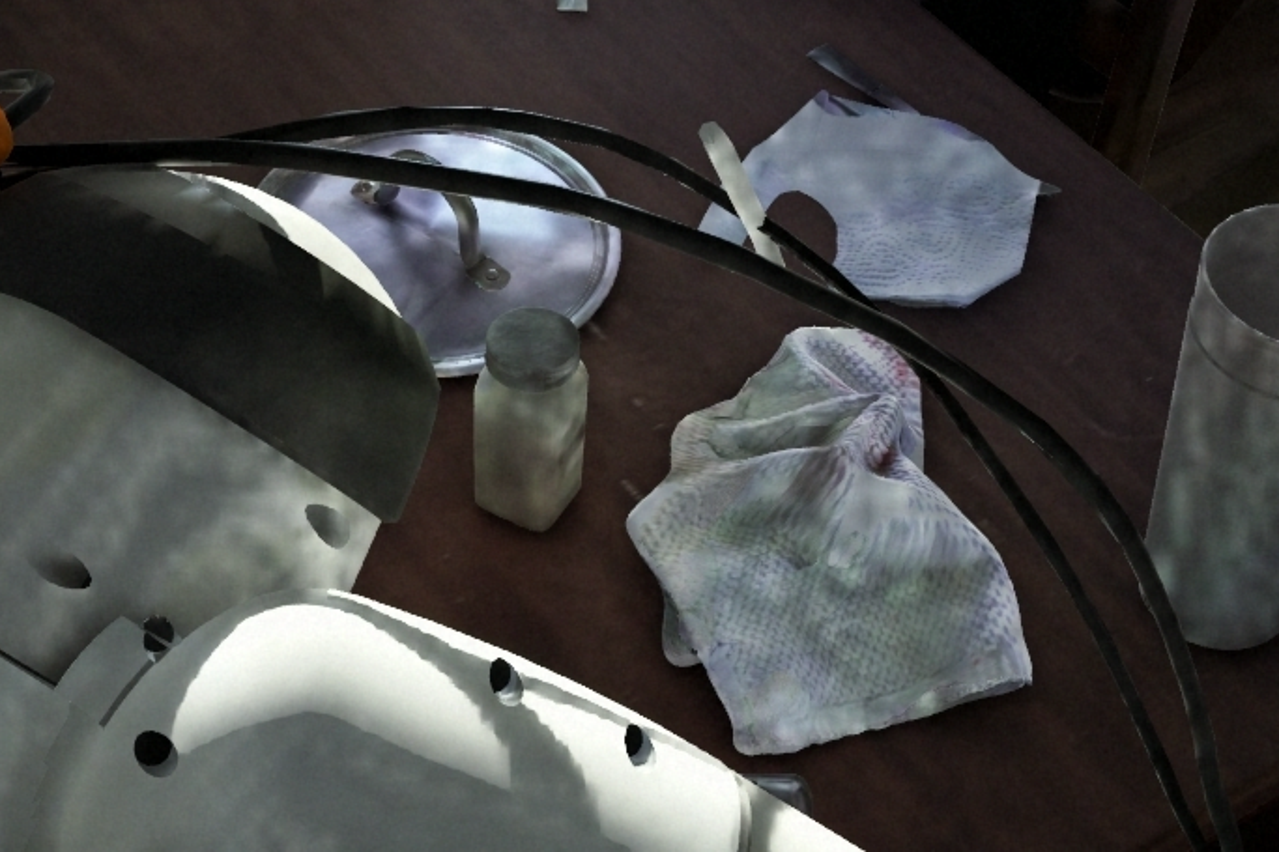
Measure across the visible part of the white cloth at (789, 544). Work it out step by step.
Physical span ≈ 13.3 cm
Opposite edges: (660, 583), (947, 497)
Span in pixels = √((947 - 660)² + (583 - 497)²) = 300 px
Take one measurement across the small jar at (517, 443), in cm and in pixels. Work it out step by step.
Physical span ≈ 5.2 cm
Opposite edges: (473, 441), (583, 447)
Span in pixels = √((583 - 473)² + (447 - 441)²) = 110 px
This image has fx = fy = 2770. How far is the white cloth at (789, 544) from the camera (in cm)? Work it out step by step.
Distance from the camera = focal length · physical span / span in pixels = 2770 · 13.3 / 300 = 122.8 cm
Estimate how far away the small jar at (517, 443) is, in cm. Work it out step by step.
Distance from the camera = focal length · physical span / span in pixels = 2770 · 5.2 / 110 = 130.9 cm
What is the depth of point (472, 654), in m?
0.52
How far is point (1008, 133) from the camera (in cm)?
149.5
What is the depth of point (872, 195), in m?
1.44
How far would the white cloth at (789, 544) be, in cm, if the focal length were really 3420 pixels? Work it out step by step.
Distance from the camera = focal length · physical span / span in pixels = 3420 · 13.3 / 300 = 151.6 cm
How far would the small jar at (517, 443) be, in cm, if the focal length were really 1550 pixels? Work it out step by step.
Distance from the camera = focal length · physical span / span in pixels = 1550 · 5.2 / 110 = 73.3 cm
